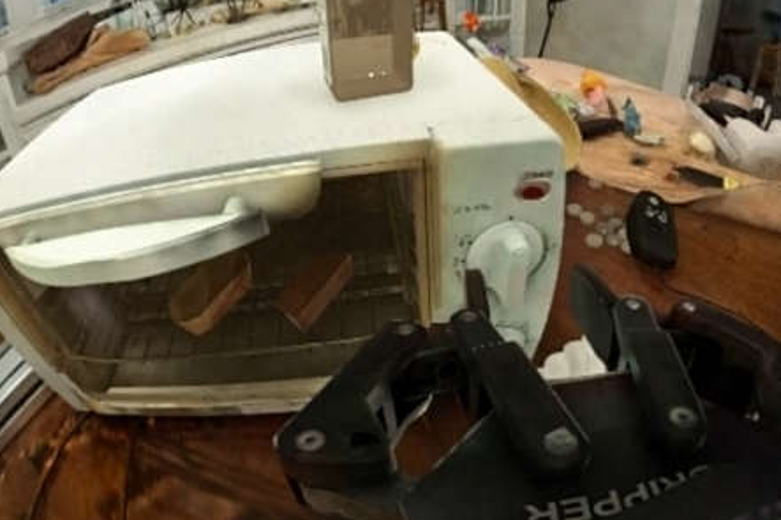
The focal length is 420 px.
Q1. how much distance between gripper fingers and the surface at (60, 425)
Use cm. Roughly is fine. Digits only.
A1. 40

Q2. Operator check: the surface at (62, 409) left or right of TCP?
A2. left

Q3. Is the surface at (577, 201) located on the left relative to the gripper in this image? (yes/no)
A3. No

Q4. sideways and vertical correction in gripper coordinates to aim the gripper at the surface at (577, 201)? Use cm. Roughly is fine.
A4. 13 right, 4 down

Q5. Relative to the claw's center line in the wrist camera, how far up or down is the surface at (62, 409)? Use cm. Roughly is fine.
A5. 15 down

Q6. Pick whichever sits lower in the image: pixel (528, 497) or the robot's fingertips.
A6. Pixel (528, 497)

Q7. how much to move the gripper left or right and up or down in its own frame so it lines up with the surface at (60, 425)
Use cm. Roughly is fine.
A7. 37 left, 16 down

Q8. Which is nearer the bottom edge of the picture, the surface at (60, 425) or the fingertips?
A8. The surface at (60, 425)

